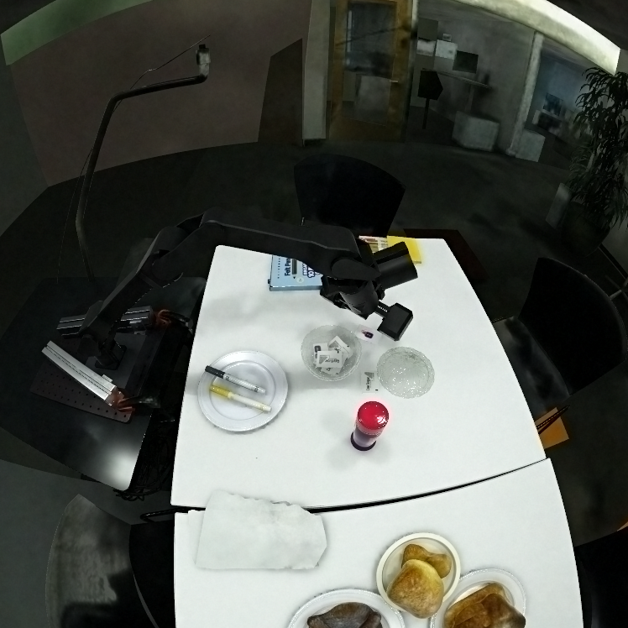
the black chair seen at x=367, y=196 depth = 129 centimetres
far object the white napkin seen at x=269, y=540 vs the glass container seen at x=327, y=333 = The glass container
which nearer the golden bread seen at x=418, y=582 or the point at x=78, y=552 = The golden bread seen at x=418, y=582
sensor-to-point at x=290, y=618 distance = 33 centimetres
